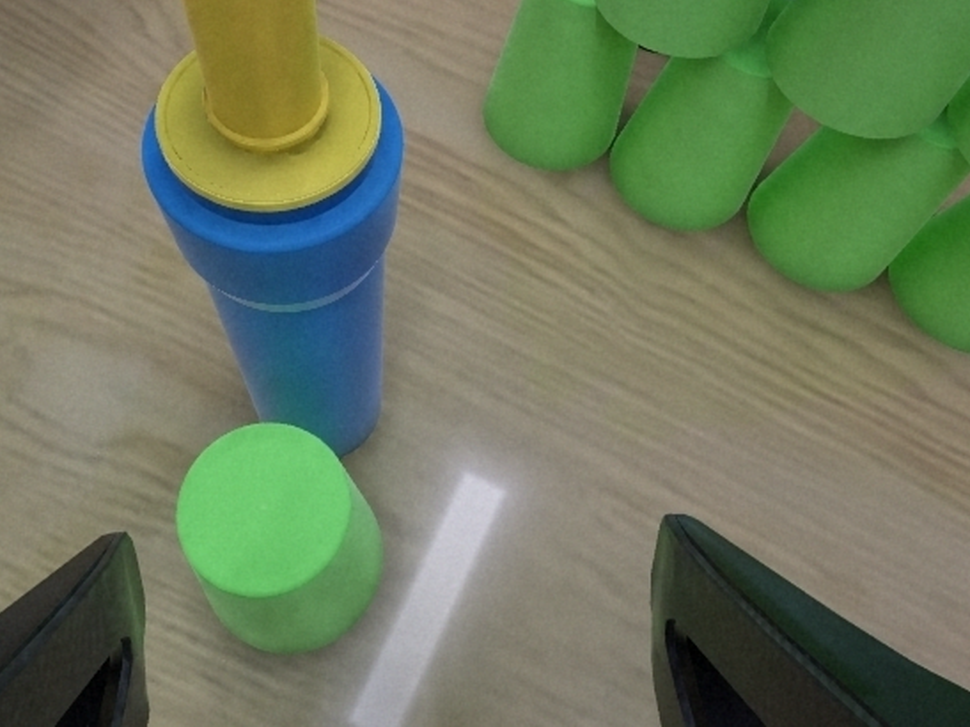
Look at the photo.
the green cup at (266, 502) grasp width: 0.05m
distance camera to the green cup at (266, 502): 0.20m
